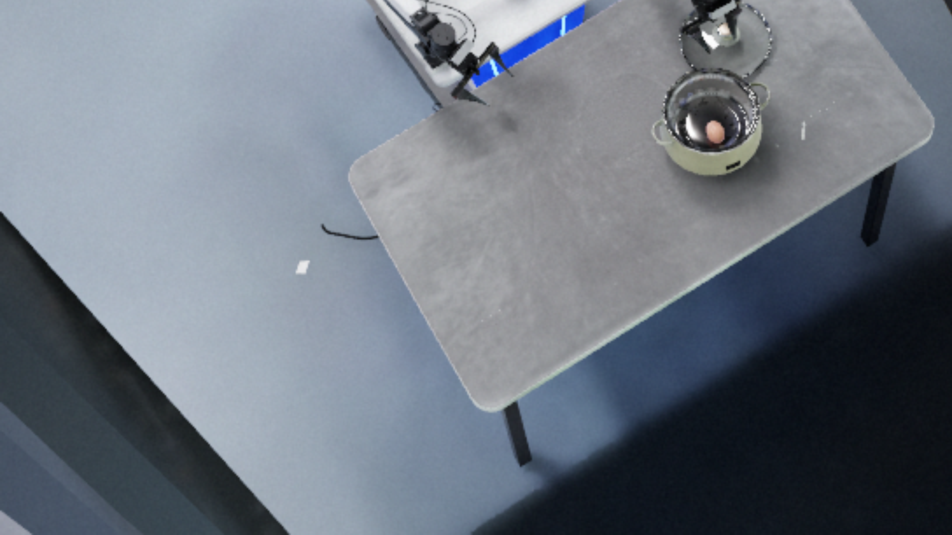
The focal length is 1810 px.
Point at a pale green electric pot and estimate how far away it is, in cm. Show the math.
Position in the image: (690, 114)
Edge pixels: (692, 171), (729, 70)
Size in pixels = √((729 - 692)² + (171 - 70)²) = 108 px
Real size ≈ 26.6 cm
Distance from the camera = focal length × real size / size in pixels = 1810 × 26.6 / 108 = 445.8 cm
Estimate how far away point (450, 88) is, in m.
5.311
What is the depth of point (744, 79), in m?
4.435
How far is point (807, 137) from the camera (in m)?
4.509
